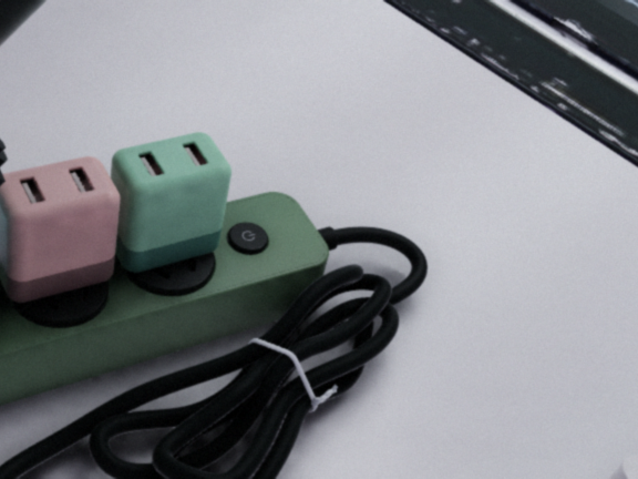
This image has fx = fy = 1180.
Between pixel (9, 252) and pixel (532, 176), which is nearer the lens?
pixel (9, 252)
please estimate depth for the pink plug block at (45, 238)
41.5 centimetres
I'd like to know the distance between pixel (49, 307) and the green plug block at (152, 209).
5.4 centimetres
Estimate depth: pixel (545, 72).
65.6 centimetres
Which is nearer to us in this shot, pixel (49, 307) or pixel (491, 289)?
pixel (49, 307)
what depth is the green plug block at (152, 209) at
43.1 centimetres
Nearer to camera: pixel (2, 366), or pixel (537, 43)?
pixel (2, 366)
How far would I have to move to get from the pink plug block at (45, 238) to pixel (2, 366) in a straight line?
5.0 centimetres
